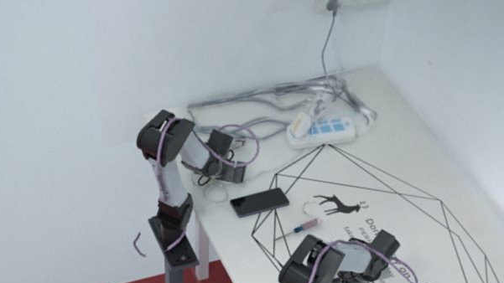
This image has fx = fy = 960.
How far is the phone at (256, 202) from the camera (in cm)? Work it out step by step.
Actual span: about 16.3 cm
Edge pixels: (233, 209), (285, 195)
Span in the image = sqrt((285 - 233)^2 + (209 - 195)^2) = 54 px
Depth = focal length * actual span / span in the image = 960 * 16.3 / 54 = 289.8 cm
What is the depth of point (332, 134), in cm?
292.4
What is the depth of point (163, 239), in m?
2.620
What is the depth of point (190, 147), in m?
2.456
